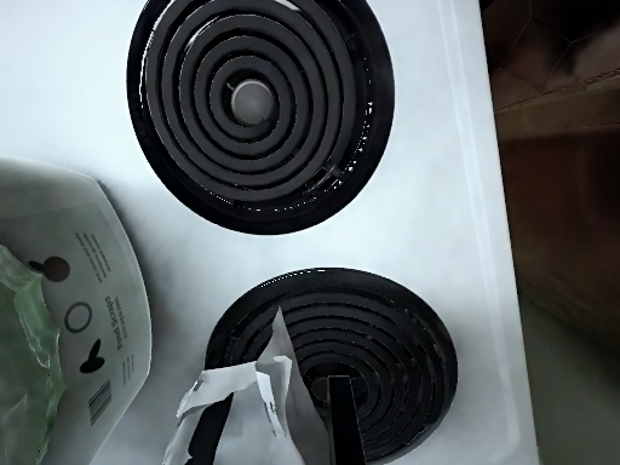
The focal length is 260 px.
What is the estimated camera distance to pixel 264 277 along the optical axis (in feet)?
0.738

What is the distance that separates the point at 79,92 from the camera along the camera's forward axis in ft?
0.617

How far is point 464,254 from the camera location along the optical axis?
0.214 meters

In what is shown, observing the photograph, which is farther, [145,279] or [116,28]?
[145,279]

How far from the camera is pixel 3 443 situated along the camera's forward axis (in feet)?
0.313

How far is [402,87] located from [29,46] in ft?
0.869

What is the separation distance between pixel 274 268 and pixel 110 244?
0.122 meters

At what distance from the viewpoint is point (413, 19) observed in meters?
0.170

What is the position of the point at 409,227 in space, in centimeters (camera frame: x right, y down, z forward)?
(8.1, -0.4, 20.9)

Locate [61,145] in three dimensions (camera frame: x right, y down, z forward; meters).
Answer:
(-0.193, -0.067, 0.199)

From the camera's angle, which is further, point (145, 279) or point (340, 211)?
point (145, 279)

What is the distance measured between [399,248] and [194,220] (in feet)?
0.563

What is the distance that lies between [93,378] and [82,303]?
0.049 metres

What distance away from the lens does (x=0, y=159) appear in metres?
0.148

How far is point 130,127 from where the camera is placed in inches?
7.63

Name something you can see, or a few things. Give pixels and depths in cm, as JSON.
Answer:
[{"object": "white paper towel", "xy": [264, 385], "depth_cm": 6.3}]

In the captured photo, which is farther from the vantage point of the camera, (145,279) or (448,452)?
(448,452)

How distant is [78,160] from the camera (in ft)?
0.662
